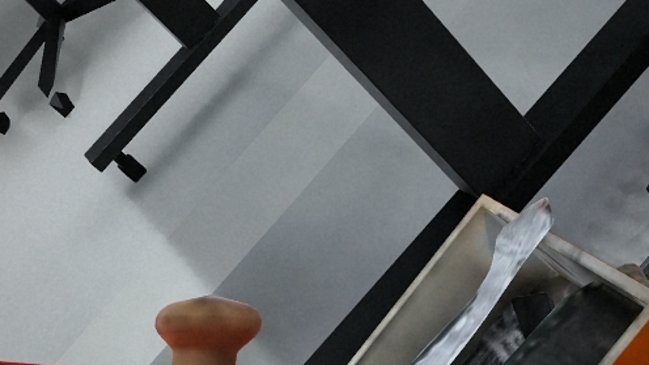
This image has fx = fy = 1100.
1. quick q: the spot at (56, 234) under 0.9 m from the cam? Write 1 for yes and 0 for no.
0
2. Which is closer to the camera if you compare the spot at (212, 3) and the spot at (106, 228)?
the spot at (106, 228)
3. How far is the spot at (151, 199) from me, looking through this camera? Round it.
1.9 m
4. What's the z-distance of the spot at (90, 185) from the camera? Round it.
2.1 m
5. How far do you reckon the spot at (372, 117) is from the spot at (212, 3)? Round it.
0.9 m
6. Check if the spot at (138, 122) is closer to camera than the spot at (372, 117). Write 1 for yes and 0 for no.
0
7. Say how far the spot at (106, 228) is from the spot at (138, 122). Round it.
0.2 m
